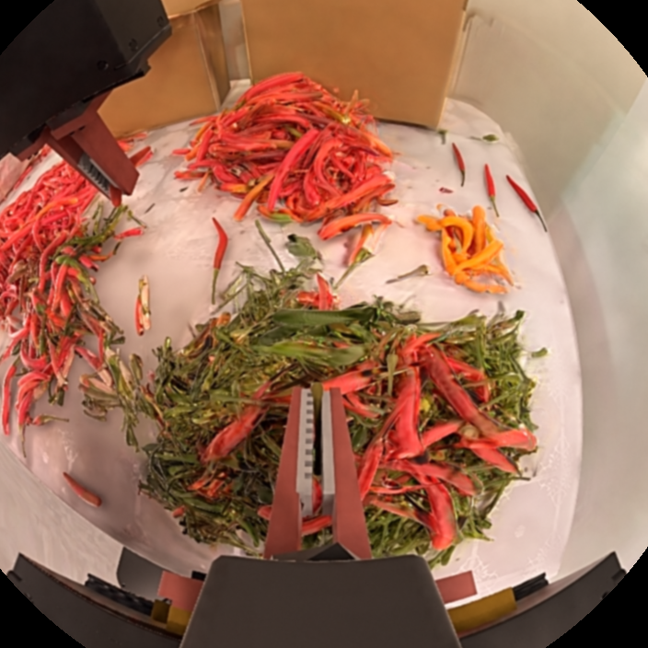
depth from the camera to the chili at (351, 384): 0.140 m
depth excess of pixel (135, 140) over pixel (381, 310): 0.136 m
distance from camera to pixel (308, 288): 0.215 m
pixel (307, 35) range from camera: 0.200 m
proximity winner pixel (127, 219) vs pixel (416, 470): pixel (416, 470)
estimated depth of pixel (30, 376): 0.160 m
